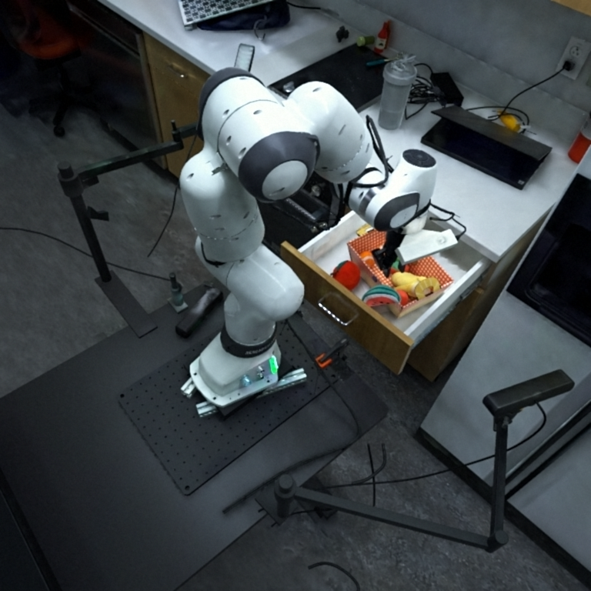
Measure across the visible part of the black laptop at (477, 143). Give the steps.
Real span: about 35.3 cm
Endpoints: (434, 124), (537, 169)
Span in pixels = sqrt((537 - 434)^2 + (169 - 124)^2) = 112 px
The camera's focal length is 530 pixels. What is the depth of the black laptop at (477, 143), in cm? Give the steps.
Depth = focal length * real span / span in pixels = 530 * 35.3 / 112 = 167.0 cm
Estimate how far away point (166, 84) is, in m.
2.235
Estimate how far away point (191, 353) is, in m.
1.336
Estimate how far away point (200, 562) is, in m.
1.064
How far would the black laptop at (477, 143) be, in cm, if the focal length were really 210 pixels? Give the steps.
Depth = focal length * real span / span in pixels = 210 * 35.3 / 112 = 66.2 cm
